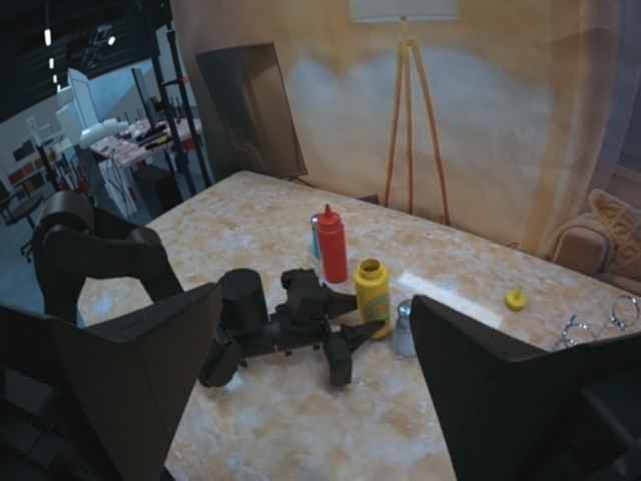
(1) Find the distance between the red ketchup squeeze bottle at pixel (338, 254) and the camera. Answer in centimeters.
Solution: 54.5 centimeters
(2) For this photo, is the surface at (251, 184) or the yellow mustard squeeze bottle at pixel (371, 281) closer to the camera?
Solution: The yellow mustard squeeze bottle at pixel (371, 281)
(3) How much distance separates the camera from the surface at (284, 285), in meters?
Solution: 0.422 meters
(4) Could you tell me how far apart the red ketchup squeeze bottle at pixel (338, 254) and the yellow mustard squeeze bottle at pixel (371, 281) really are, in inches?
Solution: 6.1 inches
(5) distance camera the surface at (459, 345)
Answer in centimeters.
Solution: 7.4 centimeters
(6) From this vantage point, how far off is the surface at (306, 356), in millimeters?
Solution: 464 millimeters
